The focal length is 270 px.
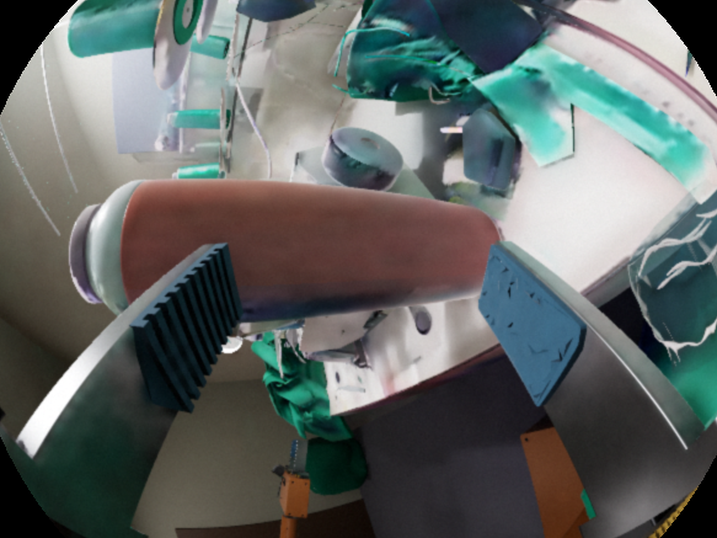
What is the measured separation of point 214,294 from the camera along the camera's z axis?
66 millimetres

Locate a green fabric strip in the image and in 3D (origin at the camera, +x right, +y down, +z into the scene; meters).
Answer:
(546, 118), at (0.135, -0.110, 0.144)

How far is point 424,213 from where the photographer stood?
0.552 feet

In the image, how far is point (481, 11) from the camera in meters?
0.152

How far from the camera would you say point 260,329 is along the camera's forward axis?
35.3cm

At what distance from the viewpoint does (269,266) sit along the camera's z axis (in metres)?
0.122

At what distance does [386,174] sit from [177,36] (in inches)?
8.63

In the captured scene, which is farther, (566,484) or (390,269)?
(566,484)

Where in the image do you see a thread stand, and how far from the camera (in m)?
(162,57), 0.121 m

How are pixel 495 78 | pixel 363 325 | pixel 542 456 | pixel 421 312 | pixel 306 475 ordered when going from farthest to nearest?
pixel 542 456, pixel 306 475, pixel 363 325, pixel 421 312, pixel 495 78

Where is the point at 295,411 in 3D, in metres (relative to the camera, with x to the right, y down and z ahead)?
(-0.173, 0.389, 0.663)

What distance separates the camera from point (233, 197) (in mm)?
120

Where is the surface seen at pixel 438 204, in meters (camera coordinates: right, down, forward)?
(0.056, -0.045, 0.184)

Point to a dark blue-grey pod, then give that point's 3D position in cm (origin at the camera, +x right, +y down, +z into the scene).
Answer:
(274, 0), at (-12.0, -38.1, 24.1)

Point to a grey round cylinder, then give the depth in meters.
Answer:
(353, 156), 0.214 meters

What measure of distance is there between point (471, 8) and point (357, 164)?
0.656 feet

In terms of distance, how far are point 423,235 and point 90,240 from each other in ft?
0.624

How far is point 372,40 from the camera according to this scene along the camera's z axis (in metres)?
0.223

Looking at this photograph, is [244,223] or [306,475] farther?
[306,475]

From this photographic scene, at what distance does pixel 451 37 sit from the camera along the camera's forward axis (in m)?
0.187

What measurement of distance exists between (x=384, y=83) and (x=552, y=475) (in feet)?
3.110
